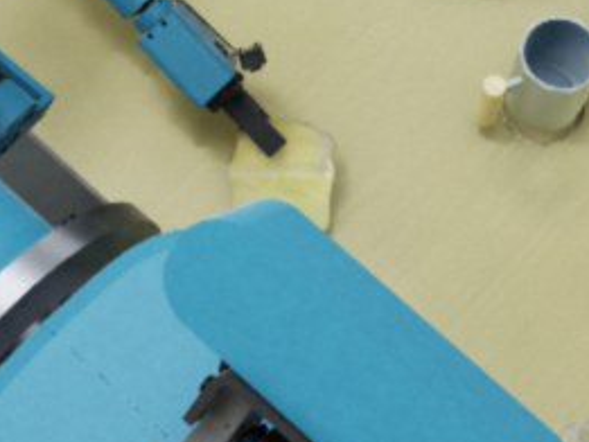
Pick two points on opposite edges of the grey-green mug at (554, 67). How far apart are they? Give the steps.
Physical size ≈ 12.1 cm
Opposite edges: (514, 117), (588, 28)
Size in the image = sqrt((588 - 514)^2 + (117 - 28)^2) = 116 px
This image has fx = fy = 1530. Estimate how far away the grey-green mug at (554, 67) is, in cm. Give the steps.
Distance from the camera = focal length * physical size / size in the image = 1530 * 12.1 / 116 = 159.6 cm
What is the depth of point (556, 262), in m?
1.54
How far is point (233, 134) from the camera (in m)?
1.55
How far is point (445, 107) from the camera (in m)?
1.58
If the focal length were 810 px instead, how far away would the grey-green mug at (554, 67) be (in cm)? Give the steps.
Distance from the camera = focal length * physical size / size in the image = 810 * 12.1 / 116 = 84.5 cm
